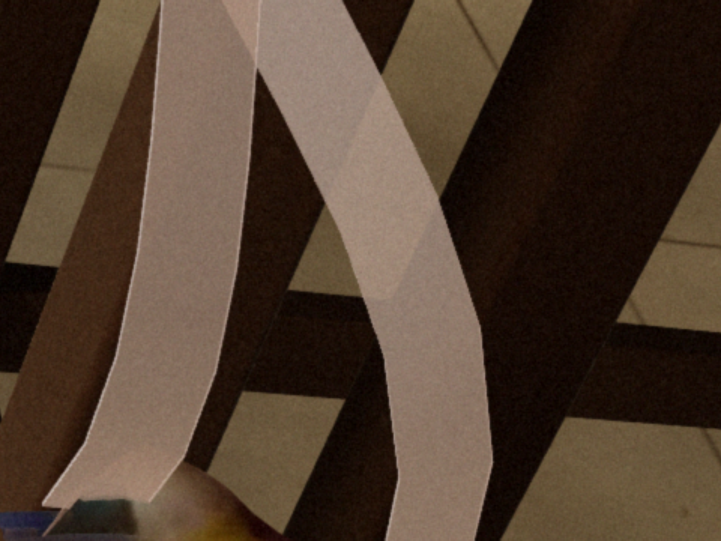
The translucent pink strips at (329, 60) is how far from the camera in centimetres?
Around 56.6 centimetres
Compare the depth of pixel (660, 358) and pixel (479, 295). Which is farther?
Pixel (660, 358)
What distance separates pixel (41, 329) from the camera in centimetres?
Around 66.2 centimetres
